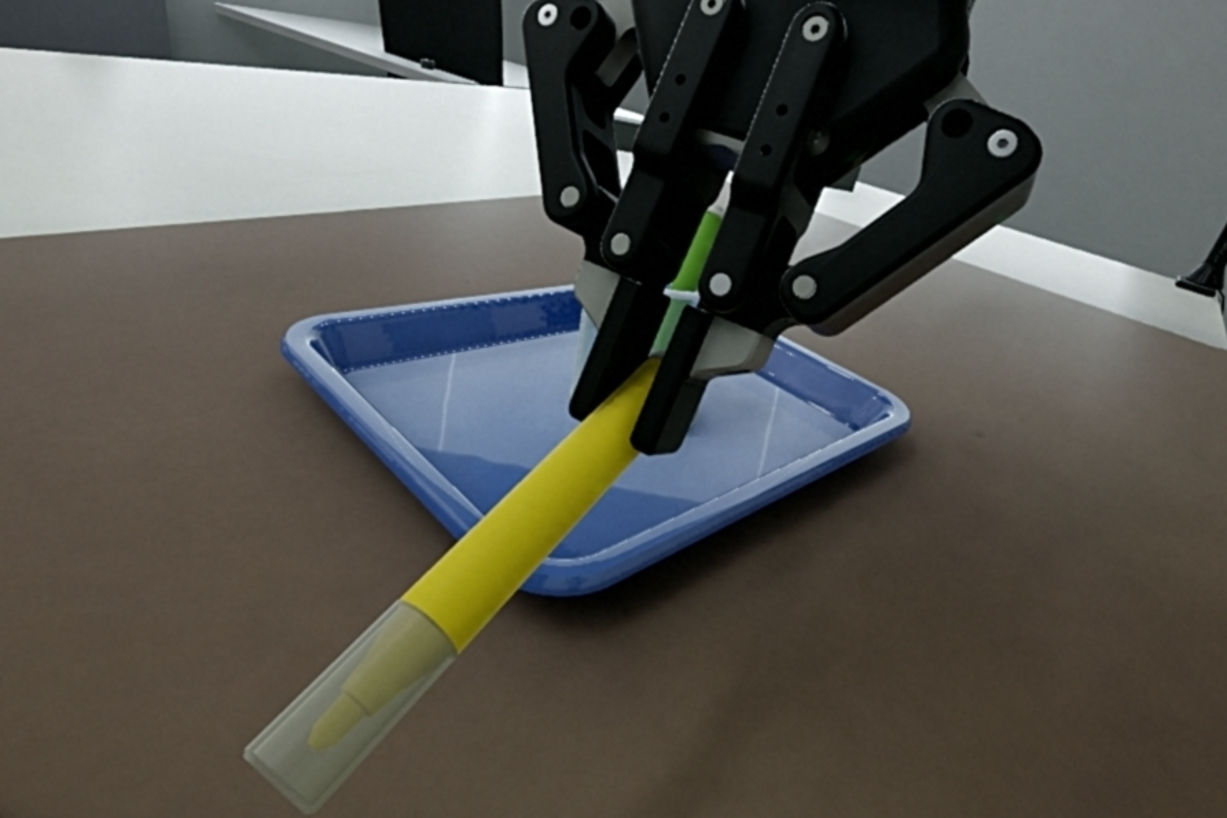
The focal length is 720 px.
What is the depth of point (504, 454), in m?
0.383
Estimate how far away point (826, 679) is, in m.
0.296
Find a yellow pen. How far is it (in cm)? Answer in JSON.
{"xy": [492, 556], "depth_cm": 14.6}
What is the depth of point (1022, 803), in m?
0.263
